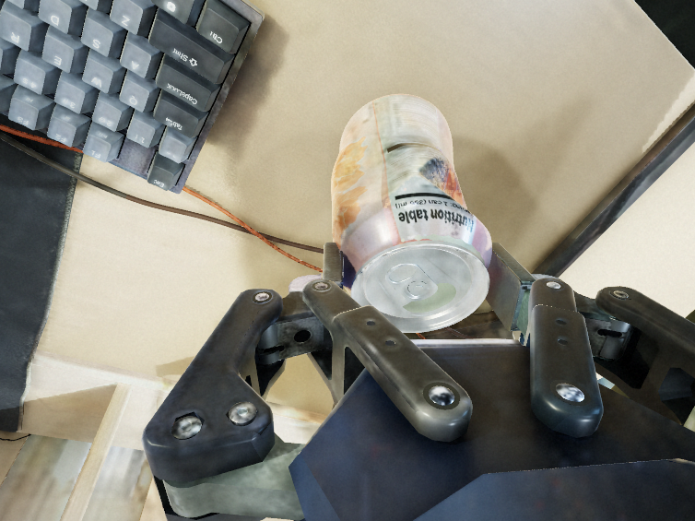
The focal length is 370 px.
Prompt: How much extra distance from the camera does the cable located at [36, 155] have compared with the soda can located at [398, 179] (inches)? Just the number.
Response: 4.6

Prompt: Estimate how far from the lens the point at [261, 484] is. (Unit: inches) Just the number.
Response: 2.7

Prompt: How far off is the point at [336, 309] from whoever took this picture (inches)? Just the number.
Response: 4.2

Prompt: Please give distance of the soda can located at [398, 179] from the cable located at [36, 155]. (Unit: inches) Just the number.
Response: 10.6

